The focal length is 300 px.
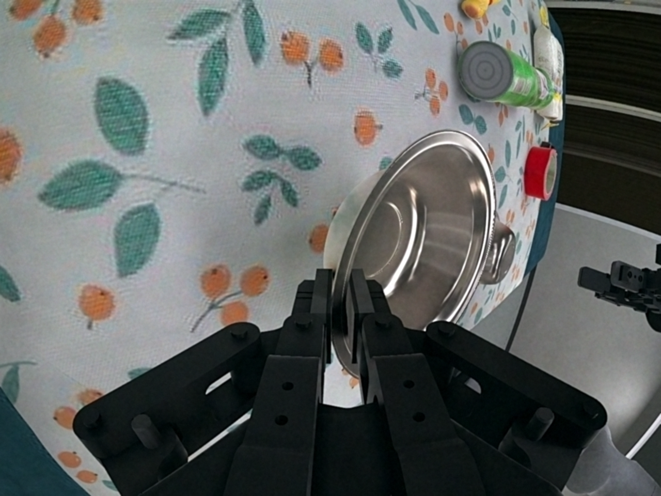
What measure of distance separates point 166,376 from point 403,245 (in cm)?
15.9

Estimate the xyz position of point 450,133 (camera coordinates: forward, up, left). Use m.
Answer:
(0.115, 0.048, -0.051)

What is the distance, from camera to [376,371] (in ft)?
0.206

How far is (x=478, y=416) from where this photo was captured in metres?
0.067

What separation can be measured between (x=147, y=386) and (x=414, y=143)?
0.111 m

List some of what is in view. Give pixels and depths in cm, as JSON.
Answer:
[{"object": "green chips can", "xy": [509, 72], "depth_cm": 22.4}, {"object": "red tape roll", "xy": [536, 159], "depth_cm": 44.4}]

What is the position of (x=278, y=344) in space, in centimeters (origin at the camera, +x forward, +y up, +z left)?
(7.7, -2.6, 1.4)

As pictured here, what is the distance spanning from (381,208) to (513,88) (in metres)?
0.222

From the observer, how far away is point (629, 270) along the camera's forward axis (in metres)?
0.171

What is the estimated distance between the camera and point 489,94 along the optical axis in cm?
25.4

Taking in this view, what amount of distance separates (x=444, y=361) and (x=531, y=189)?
544 millimetres

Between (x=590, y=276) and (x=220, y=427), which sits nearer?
(x=220, y=427)

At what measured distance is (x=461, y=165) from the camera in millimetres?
139

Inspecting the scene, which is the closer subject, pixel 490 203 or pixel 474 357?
pixel 474 357

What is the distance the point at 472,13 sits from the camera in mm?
238

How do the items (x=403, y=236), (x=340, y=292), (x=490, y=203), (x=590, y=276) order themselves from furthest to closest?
(x=590, y=276) > (x=403, y=236) > (x=490, y=203) > (x=340, y=292)

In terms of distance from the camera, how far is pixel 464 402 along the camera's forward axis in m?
0.077

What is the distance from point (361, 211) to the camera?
9.6 cm
